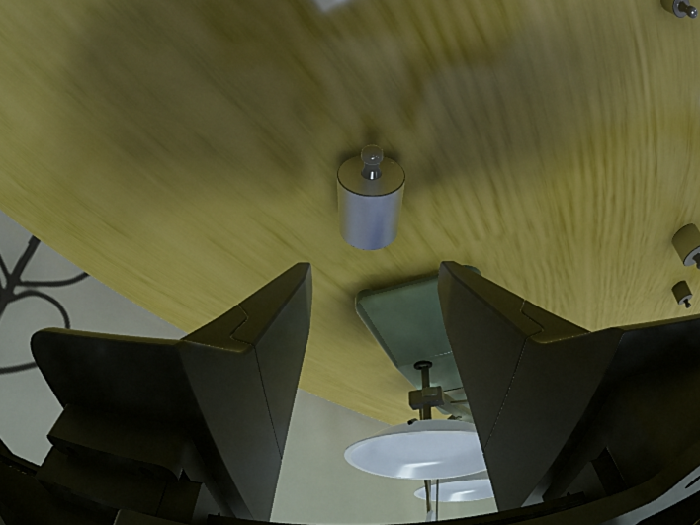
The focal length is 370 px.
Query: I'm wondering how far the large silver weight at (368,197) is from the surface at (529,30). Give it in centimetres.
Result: Straight line: 7.6 centimetres.
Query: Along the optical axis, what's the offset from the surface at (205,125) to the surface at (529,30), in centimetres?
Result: That's about -2.9 centimetres.
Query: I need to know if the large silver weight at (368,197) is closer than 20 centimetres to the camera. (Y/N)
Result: Y.
